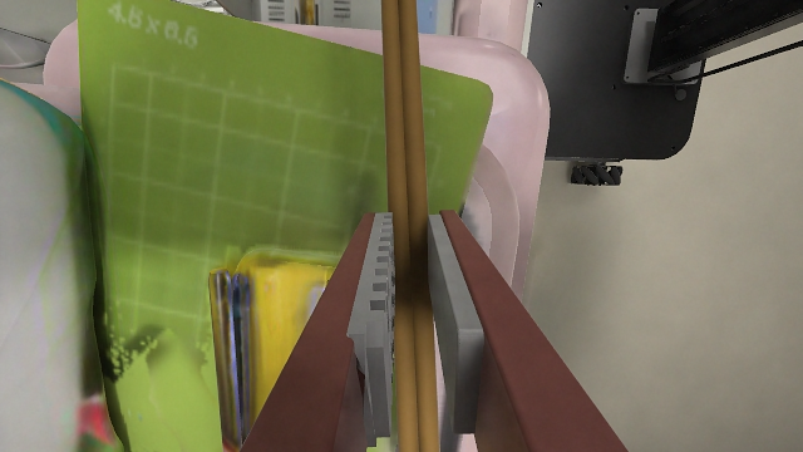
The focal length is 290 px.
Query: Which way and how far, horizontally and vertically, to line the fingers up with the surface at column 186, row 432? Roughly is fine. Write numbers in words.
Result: Left by nine centimetres, then down by ten centimetres
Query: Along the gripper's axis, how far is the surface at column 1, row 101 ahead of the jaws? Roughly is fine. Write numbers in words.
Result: Two centimetres
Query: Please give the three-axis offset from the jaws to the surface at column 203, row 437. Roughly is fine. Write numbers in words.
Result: Left by nine centimetres, then down by ten centimetres, then forward by one centimetre
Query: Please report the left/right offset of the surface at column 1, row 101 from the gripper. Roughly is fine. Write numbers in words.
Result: Left by twelve centimetres
